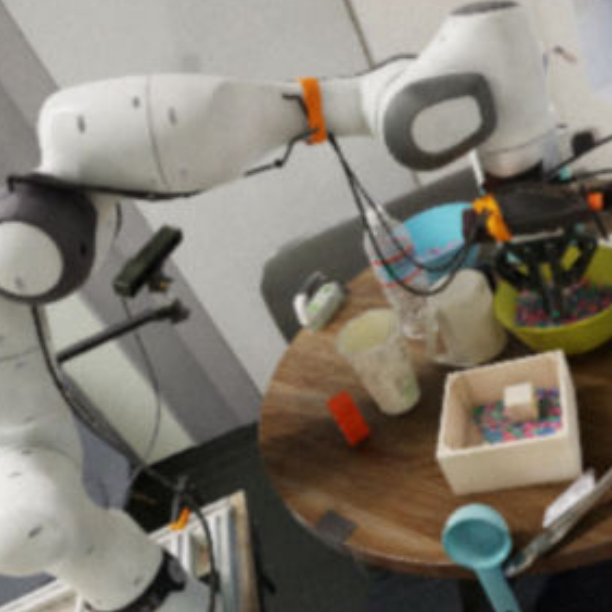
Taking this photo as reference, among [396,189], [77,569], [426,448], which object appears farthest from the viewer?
[396,189]

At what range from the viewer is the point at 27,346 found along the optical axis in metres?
0.73

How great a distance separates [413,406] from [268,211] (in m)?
1.75

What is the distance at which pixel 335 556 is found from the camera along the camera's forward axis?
2034 mm

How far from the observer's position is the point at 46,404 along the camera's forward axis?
0.76m

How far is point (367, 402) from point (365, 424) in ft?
0.22

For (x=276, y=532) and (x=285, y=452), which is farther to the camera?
(x=276, y=532)

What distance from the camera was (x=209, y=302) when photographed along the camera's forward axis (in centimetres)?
264.1

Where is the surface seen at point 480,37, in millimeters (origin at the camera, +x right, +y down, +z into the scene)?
(165, -247, 624)

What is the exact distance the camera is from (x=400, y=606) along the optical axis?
1763 mm

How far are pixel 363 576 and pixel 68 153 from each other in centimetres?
163.6

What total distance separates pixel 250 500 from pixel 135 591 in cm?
164.7

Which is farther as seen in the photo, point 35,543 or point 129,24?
point 129,24

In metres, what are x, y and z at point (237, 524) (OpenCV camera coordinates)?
(-0.123, 0.403, 1.198)

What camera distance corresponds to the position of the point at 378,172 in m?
2.43

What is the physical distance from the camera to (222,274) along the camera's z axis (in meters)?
2.59

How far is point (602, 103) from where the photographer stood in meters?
1.93
